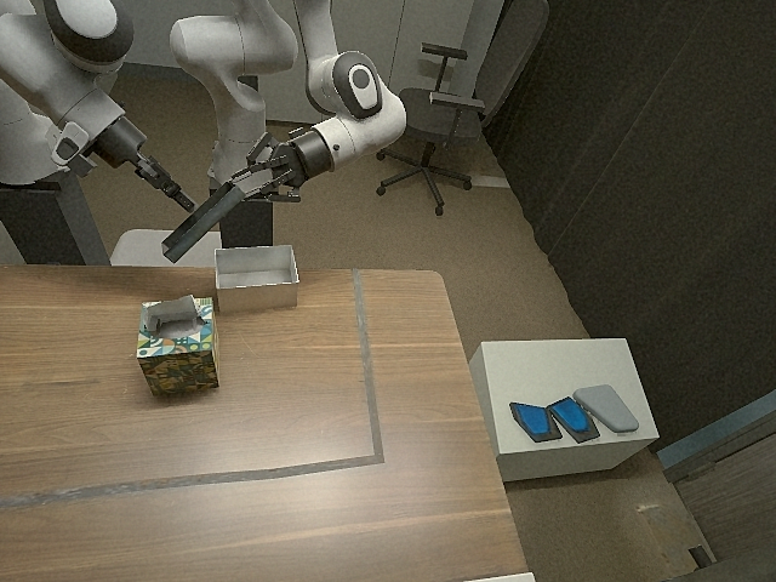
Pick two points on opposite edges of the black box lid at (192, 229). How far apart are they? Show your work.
Actual size ≈ 16.1 cm
Edge pixels: (165, 256), (238, 185)
Size in the image = √((238 − 165)² + (256 − 185)²) = 102 px
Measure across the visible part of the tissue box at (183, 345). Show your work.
Actual size ≈ 13.3 cm
Edge pixels: (137, 350), (218, 343)
Size in the image = √((218 − 137)² + (350 − 343)²) = 81 px
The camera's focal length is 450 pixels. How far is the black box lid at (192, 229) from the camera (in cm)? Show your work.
Distance = focal length × actual size / size in the image = 450 × 16.1 / 102 = 71.0 cm
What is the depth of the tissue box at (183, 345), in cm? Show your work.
Distance = focal length × actual size / size in the image = 450 × 13.3 / 81 = 73.9 cm
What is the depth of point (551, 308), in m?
2.372
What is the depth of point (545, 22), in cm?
199.2
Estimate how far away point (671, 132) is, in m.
1.799
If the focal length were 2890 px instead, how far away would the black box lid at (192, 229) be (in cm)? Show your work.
Distance = focal length × actual size / size in the image = 2890 × 16.1 / 102 = 456.2 cm
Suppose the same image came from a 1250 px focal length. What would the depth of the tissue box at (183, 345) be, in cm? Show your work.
Distance = focal length × actual size / size in the image = 1250 × 13.3 / 81 = 205.2 cm
